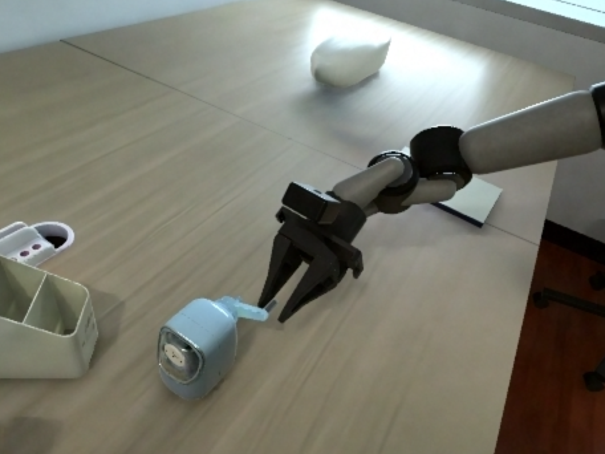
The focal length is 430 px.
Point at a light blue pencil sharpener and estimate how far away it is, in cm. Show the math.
Location: (186, 368)
Endpoints: (167, 386), (233, 298)
Size in the image = sqrt((233 - 167)^2 + (386 - 298)^2) = 110 px
Physical size ≈ 10.7 cm
Depth = focal length * physical size / size in the image = 430 * 10.7 / 110 = 41.8 cm
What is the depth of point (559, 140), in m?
0.408
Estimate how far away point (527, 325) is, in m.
1.638
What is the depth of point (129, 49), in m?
1.132
